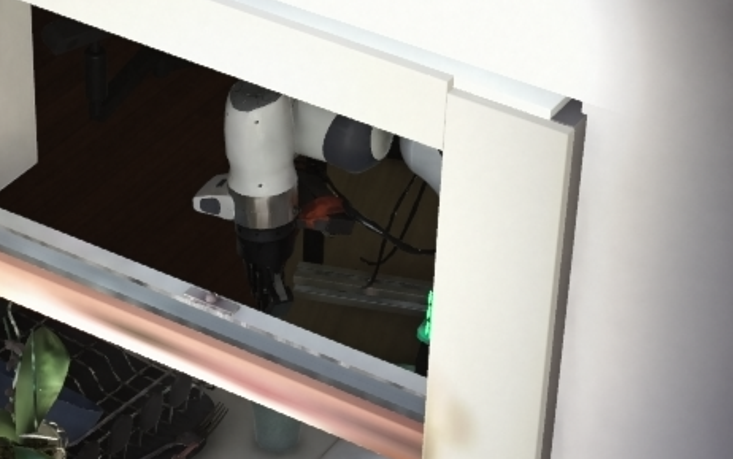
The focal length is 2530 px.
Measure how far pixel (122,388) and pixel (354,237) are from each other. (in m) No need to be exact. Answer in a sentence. The 3D distance between pixel (122,388) and pixel (354,237) comes to 0.6 m.
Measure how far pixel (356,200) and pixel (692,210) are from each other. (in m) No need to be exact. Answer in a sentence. The 3D distance between pixel (356,200) and pixel (692,210) comes to 2.0 m.
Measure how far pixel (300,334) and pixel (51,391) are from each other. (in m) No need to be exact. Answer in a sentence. The 3D distance between pixel (300,334) and pixel (51,391) comes to 0.5 m.
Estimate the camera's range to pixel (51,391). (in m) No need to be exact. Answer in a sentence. The estimated depth of pixel (51,391) from the camera is 2.7 m.
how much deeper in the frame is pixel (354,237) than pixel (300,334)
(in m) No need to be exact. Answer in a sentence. The front-to-back separation from pixel (300,334) back to pixel (354,237) is 1.5 m.
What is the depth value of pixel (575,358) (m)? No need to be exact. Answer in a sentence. The distance from the camera to pixel (575,358) comes out to 2.0 m.
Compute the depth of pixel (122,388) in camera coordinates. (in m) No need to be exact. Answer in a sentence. Measured from the camera, pixel (122,388) is 3.4 m away.
